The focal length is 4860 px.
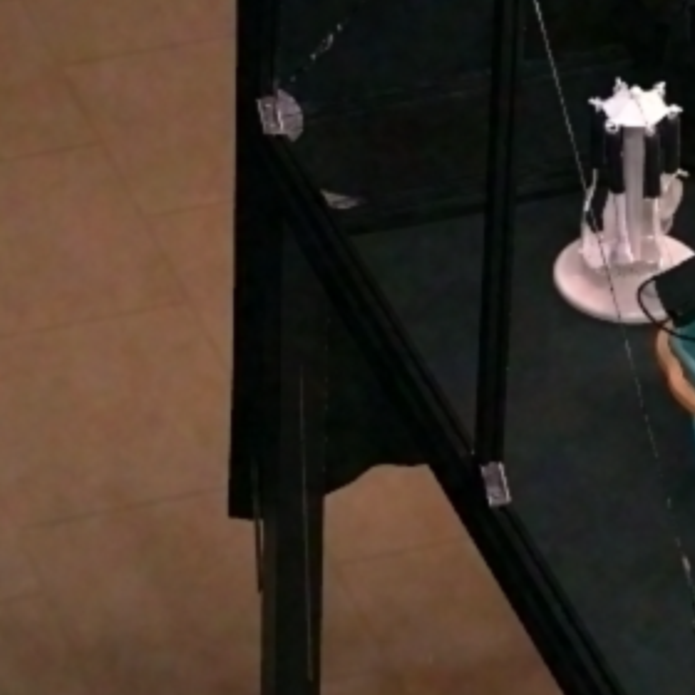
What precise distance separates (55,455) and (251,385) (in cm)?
72.8

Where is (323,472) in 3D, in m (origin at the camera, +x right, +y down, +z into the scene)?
(-0.024, 0.125, 4.845)

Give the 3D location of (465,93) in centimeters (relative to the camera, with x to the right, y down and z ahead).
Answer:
(11.4, -24.6, 469.5)

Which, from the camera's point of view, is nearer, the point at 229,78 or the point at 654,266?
the point at 654,266

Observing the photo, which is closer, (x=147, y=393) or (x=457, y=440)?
(x=457, y=440)

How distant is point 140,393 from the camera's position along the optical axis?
18.241 ft

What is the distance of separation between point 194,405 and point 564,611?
153.2 cm

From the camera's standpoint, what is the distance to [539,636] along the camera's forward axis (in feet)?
13.37

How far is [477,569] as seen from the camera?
5.32 meters

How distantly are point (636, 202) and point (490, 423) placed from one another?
357mm

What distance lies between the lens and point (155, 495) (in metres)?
5.41

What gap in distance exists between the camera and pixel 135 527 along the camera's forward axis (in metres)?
5.37

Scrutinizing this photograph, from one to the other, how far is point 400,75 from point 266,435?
0.39m

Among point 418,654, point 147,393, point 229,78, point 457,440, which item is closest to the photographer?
point 457,440

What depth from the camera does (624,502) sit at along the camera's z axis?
4.20 metres

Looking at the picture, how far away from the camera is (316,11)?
4601 mm

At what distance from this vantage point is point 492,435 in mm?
4154

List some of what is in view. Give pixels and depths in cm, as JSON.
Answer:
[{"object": "kitchen utensil", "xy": [671, 145], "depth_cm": 435.6}, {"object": "toy utensil", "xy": [651, 189], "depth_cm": 434.1}, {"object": "toy slotted turner", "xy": [587, 234], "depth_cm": 445.2}, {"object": "toy skimmer", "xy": [619, 266], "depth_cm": 438.2}]
